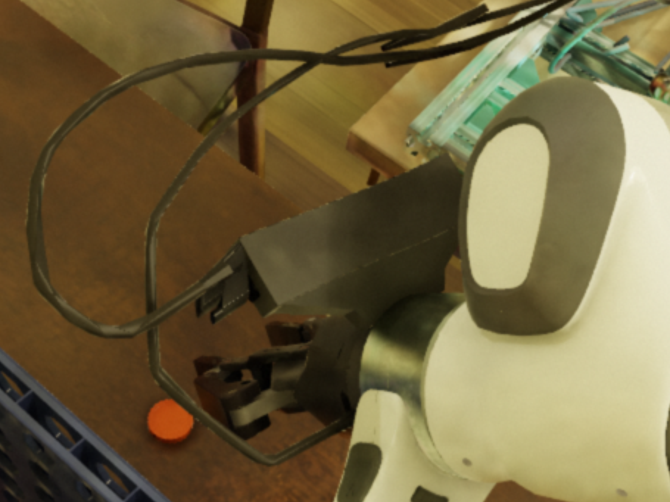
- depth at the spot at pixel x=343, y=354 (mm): 544
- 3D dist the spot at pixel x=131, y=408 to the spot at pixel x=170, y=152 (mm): 236
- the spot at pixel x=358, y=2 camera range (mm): 2136
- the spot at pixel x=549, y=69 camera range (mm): 1017
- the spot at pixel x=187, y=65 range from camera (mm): 503
